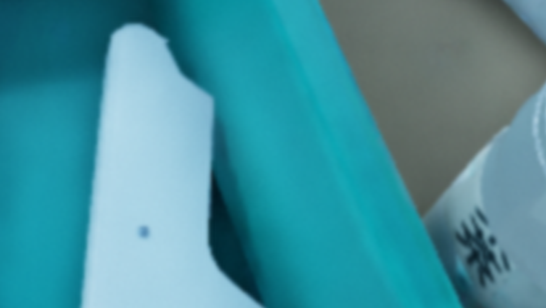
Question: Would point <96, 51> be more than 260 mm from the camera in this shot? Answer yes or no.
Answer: Yes

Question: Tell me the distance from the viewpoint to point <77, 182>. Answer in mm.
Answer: 365 mm

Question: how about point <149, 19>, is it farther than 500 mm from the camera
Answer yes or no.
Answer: No

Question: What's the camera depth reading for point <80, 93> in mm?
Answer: 380 mm

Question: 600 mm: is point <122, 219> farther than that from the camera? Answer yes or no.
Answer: No

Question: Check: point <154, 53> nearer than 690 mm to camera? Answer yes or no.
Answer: Yes

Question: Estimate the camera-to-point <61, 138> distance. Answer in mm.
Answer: 371 mm

